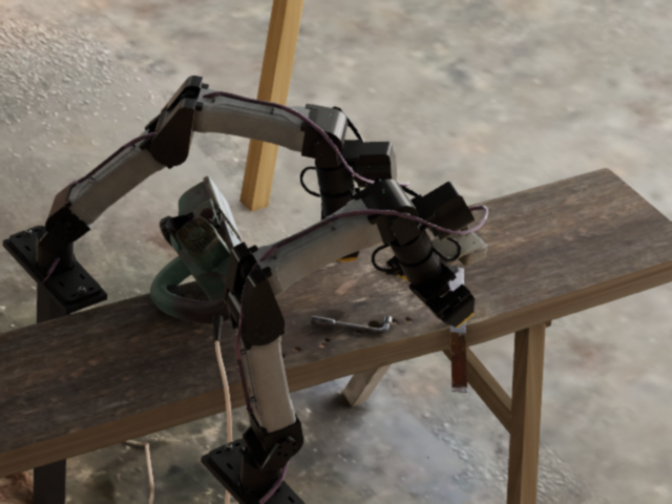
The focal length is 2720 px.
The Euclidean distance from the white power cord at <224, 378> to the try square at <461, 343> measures 0.43m.
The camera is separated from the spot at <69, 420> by 4.32m.
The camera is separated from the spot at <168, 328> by 4.51m.
